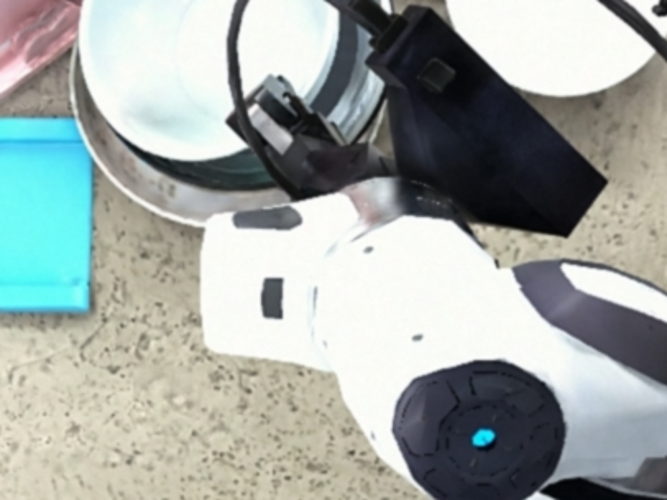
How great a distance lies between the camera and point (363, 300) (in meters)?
1.285

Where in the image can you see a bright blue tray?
(7, 176)

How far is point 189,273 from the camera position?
1.648m

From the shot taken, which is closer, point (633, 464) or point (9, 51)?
point (633, 464)

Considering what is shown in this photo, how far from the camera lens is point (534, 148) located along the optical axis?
138.3 cm

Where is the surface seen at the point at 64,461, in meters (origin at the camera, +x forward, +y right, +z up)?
(1.620, -0.147, -0.115)

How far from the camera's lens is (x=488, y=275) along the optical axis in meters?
1.292

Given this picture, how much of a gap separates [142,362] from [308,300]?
308mm

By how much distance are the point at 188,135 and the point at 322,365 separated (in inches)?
10.55

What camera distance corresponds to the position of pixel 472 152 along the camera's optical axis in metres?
1.370

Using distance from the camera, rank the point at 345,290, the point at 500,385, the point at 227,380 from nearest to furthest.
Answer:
the point at 500,385
the point at 345,290
the point at 227,380

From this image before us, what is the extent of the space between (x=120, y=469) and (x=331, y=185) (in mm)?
293

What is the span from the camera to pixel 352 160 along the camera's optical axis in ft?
4.621

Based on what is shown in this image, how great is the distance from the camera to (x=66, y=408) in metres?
1.628

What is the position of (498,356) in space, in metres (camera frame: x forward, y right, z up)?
(1.228, 0.068, -0.044)

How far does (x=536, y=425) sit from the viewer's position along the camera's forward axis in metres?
1.234

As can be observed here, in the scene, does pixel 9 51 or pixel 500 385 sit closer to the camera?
pixel 500 385

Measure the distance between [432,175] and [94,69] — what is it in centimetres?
28.6
